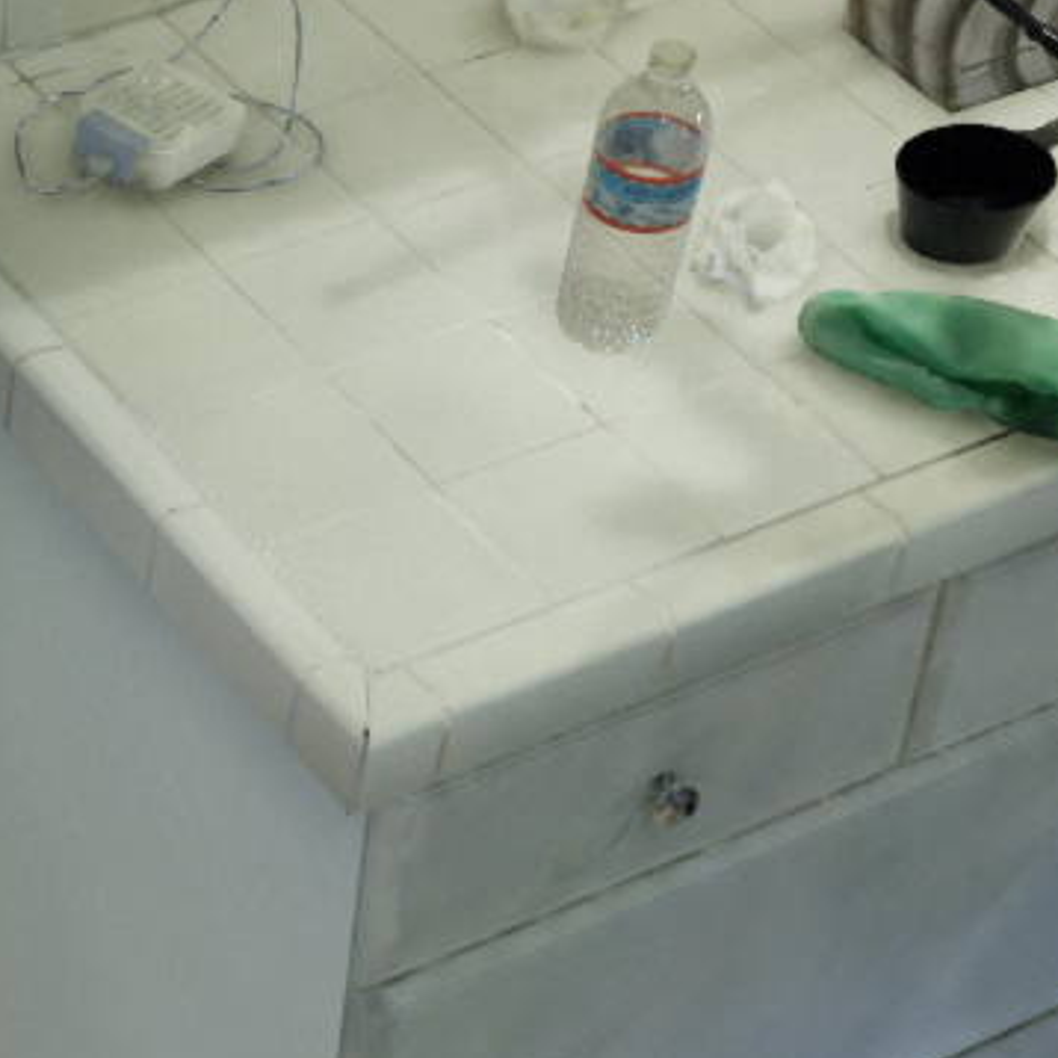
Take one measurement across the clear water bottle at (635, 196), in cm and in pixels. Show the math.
True span ≈ 6.3 cm
Opposite edges: (582, 183), (694, 211)
Apparent span = √((694 − 582)² + (211 − 183)²) = 115 px
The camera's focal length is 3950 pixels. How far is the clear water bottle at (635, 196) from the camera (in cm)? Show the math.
Distance = focal length × true span / apparent span = 3950 × 6.3 / 115 = 216.4 cm
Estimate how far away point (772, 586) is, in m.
2.088
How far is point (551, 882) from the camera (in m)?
2.166
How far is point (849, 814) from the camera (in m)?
2.282
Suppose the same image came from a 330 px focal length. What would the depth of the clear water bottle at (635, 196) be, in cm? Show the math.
Distance = focal length × true span / apparent span = 330 × 6.3 / 115 = 18.1 cm
